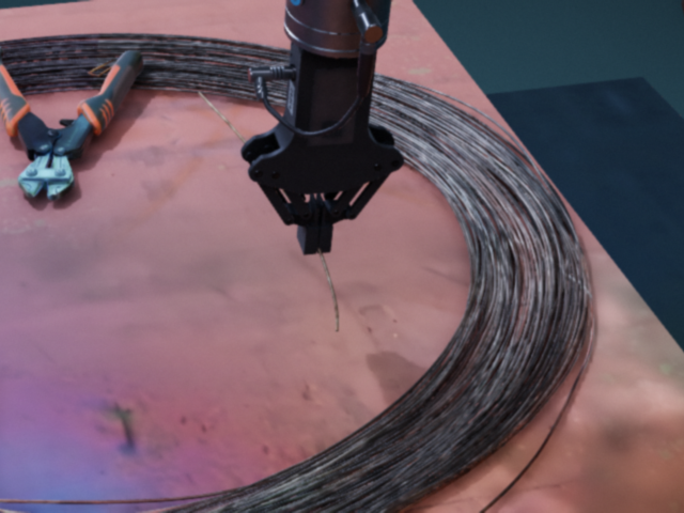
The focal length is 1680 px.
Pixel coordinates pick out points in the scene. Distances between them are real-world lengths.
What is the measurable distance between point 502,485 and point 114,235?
0.35 metres

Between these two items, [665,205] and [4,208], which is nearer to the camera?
[4,208]

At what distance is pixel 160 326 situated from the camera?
102.5 cm

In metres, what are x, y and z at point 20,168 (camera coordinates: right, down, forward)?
(-0.228, -0.063, 1.192)

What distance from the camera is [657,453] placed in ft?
3.04

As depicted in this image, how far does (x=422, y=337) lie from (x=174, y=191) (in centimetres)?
24.0

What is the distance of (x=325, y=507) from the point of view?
2.870 feet

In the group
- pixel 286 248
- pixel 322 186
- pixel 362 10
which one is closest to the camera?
pixel 362 10

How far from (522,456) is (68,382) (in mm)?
265

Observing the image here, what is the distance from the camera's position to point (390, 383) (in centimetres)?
97.8

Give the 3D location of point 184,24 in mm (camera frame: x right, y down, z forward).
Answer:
(-132, -195, 1408)

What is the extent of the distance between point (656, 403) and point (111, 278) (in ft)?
1.15

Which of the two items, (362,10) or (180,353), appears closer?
(362,10)

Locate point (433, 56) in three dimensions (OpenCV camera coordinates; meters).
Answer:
(0.074, -0.162, 1.361)

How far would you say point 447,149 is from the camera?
1.21 m

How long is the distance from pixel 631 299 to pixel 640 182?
5.603ft

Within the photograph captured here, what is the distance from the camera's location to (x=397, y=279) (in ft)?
3.52

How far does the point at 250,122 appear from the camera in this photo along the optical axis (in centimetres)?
125.7

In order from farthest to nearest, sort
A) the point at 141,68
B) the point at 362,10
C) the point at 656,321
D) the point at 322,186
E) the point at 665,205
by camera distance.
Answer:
1. the point at 665,205
2. the point at 141,68
3. the point at 656,321
4. the point at 322,186
5. the point at 362,10

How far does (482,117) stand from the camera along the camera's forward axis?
4.165ft

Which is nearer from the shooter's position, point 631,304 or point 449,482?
point 449,482

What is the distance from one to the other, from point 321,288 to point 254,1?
45.9 cm

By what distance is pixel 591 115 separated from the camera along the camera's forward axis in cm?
293.1
